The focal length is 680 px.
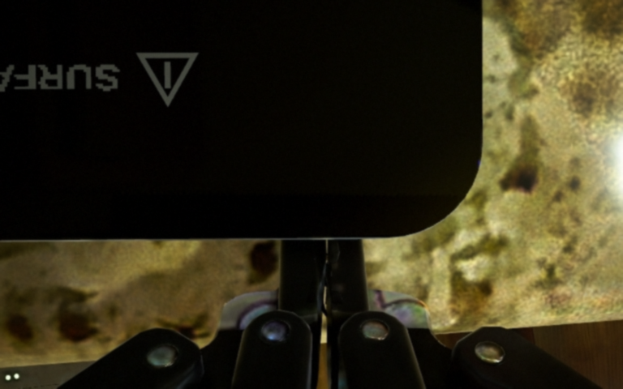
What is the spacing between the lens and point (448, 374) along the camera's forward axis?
11.3 cm

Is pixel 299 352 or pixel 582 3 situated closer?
pixel 299 352

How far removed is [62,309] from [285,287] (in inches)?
3.04

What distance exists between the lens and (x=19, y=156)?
114 millimetres

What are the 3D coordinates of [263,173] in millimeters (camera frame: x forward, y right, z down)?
(115, -8, -4)

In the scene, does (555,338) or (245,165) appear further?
(555,338)

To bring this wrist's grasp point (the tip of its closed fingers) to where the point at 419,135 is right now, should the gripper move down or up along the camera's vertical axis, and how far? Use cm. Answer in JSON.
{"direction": "up", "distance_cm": 2.3}

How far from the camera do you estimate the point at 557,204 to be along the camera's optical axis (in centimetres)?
17.8

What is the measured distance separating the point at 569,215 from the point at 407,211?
0.081 meters

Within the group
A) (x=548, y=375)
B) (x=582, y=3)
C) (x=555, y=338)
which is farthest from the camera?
(x=555, y=338)

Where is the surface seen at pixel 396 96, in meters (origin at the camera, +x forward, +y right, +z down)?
(0.115, 0.014, -0.016)

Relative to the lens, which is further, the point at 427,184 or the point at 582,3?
the point at 582,3

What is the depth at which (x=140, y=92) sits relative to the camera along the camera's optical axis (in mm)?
114

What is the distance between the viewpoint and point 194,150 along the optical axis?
4.52 inches

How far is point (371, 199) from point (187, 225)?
0.031 meters

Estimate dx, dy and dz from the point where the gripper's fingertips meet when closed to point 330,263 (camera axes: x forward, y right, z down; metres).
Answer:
(-0.024, 0.001, 0.001)

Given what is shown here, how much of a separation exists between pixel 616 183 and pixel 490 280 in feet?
0.136

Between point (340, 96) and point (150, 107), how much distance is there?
32mm

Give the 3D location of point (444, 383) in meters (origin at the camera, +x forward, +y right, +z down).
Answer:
(0.112, 0.022, 0.031)

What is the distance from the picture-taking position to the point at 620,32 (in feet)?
0.582

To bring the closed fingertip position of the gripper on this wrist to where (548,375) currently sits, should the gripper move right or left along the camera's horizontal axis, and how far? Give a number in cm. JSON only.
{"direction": "right", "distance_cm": 3.4}

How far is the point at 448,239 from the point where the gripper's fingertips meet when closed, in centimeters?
3.7

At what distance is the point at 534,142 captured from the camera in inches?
7.00

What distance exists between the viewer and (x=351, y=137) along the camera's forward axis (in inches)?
4.53

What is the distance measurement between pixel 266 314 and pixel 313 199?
22 mm

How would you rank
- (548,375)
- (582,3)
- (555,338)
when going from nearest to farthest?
(548,375), (582,3), (555,338)

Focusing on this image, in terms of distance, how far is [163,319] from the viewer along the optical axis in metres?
0.178
